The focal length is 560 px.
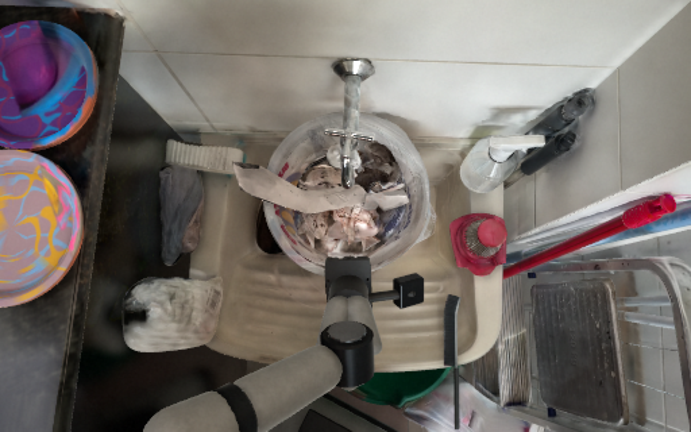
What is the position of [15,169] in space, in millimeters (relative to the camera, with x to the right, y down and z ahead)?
(-350, -49, 596)

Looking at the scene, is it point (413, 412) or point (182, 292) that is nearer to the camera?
point (182, 292)

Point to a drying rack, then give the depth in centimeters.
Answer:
[622,316], 103.2 centimeters

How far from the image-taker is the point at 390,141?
91.8 cm

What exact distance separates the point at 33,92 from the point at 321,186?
1.498 feet

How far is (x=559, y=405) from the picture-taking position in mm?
1161

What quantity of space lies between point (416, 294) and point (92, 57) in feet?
1.68

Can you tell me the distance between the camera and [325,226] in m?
0.94

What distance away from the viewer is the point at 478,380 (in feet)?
5.44

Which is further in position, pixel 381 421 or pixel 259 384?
pixel 381 421

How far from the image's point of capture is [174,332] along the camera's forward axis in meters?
0.90

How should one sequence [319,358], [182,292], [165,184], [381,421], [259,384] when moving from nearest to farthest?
[259,384], [319,358], [182,292], [165,184], [381,421]

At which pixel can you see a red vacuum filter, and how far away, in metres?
[479, 253], 0.970 metres

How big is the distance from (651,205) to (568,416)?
63.5cm

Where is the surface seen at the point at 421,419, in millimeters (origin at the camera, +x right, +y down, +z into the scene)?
(202, 538, 1488)

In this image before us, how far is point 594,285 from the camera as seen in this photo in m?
1.05

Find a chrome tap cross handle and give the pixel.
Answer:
(347, 138)

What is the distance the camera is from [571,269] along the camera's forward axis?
40.34 inches

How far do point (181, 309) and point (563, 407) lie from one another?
787mm

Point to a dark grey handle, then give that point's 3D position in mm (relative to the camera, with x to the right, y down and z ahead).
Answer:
(568, 114), at (325, -148, 817)

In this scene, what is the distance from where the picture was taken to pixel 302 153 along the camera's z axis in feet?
3.13
